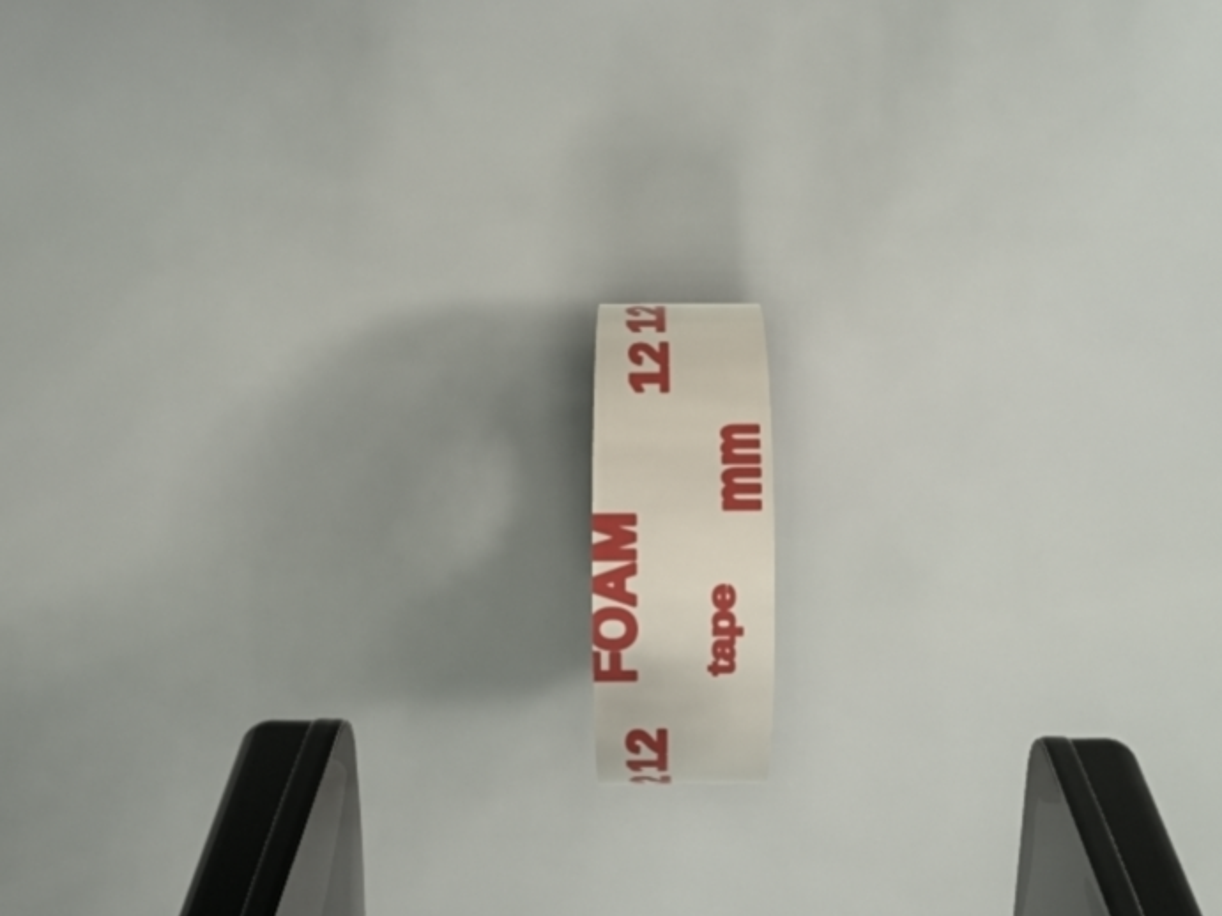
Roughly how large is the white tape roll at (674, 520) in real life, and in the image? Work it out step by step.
Real size ≈ 4.3 cm
Opposite edges: (683, 304), (683, 783)
Size in the image = 783 − 304 = 479 px
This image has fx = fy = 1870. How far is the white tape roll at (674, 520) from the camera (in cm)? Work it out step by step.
Depth = focal length × real size / size in the image = 1870 × 4.3 / 479 = 16.8 cm
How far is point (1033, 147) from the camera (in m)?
0.197
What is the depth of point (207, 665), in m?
0.214
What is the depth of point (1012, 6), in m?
0.192
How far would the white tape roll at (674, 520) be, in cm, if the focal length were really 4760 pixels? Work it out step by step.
Depth = focal length × real size / size in the image = 4760 × 4.3 / 479 = 42.7 cm
